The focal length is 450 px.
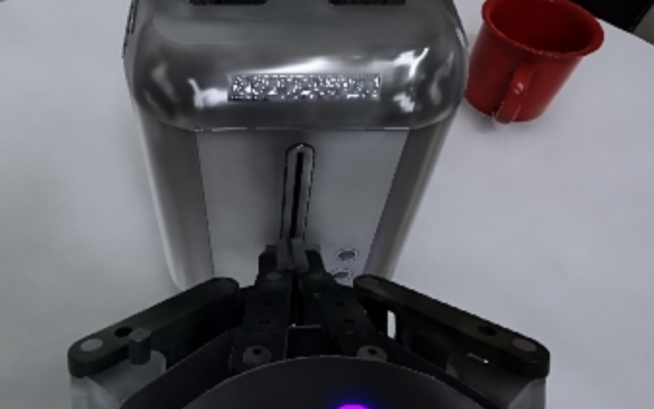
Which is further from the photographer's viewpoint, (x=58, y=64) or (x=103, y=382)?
(x=58, y=64)

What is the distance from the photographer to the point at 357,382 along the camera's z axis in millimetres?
70

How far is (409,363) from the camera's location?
0.402ft

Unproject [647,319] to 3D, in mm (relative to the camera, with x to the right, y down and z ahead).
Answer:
(200, 68, 340)

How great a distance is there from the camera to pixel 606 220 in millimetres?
380

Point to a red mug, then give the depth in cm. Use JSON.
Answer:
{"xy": [519, 68], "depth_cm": 36.6}

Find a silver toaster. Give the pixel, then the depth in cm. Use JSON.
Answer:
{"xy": [321, 60], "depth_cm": 16.0}

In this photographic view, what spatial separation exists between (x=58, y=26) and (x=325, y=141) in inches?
16.71

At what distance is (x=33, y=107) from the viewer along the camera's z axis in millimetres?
369

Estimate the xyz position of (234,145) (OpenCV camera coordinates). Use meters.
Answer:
(-0.037, -0.024, 0.170)

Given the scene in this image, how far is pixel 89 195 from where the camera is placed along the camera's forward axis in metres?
0.330

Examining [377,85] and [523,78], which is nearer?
[377,85]

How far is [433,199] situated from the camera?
370 mm

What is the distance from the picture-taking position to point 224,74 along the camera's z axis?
154 millimetres

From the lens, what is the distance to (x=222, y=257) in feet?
0.764

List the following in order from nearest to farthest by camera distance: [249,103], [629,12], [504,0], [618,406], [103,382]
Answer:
[103,382] < [249,103] < [618,406] < [504,0] < [629,12]

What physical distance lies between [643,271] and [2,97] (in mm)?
532

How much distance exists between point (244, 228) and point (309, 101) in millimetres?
79

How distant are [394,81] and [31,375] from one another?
0.264 metres
